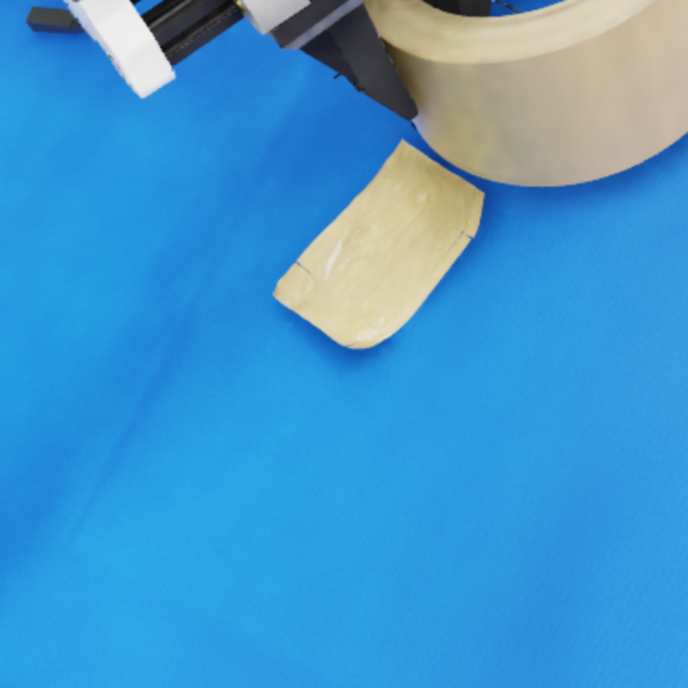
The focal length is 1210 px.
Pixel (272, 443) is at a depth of 38.7 centimetres.
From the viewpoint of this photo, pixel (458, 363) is 36.5 centimetres away.
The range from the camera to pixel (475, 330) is 36.7 centimetres.
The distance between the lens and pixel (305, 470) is 37.7 centimetres.
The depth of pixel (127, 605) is 38.9 centimetres.
